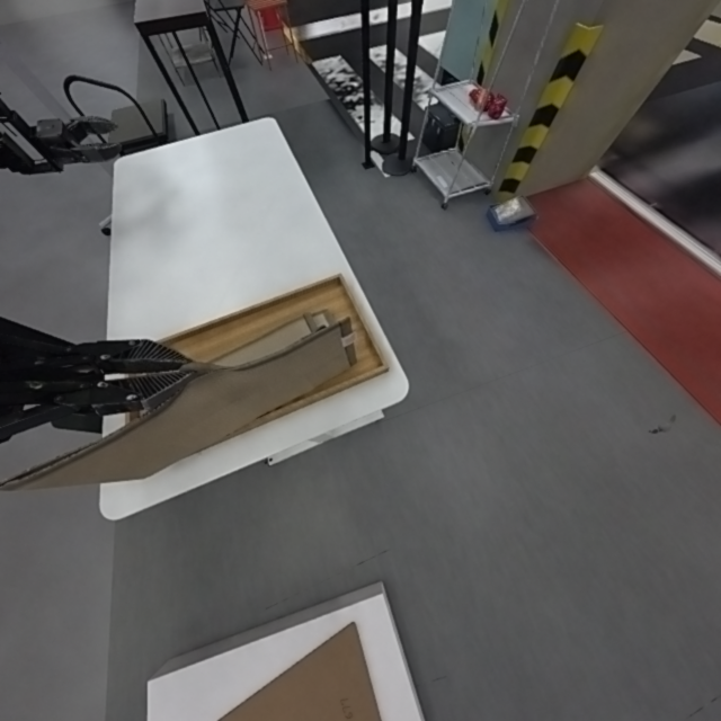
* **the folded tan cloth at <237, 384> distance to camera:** 30.2 cm
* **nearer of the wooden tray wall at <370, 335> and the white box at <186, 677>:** The wooden tray wall
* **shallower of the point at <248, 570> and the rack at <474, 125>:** The point at <248, 570>
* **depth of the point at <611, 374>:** 123.4 cm
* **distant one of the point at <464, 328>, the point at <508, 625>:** The point at <464, 328>
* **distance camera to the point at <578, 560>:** 94.3 cm
